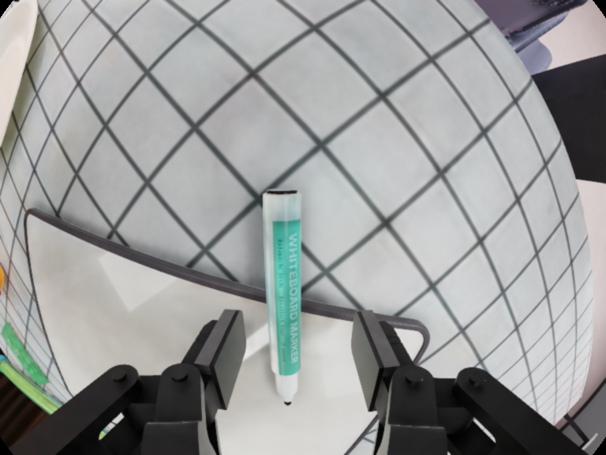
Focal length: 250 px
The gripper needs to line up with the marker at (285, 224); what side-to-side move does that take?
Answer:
Left 0.2 in
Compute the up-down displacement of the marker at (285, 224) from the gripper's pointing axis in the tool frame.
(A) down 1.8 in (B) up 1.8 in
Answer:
B
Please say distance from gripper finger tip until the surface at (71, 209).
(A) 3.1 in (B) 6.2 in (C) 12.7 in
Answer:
B
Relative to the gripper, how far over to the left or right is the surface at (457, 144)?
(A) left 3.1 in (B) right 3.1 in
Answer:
B
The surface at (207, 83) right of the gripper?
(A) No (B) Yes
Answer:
A
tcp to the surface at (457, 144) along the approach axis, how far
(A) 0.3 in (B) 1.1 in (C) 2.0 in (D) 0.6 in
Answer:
B
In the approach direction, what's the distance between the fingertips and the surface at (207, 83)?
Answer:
1.1 in
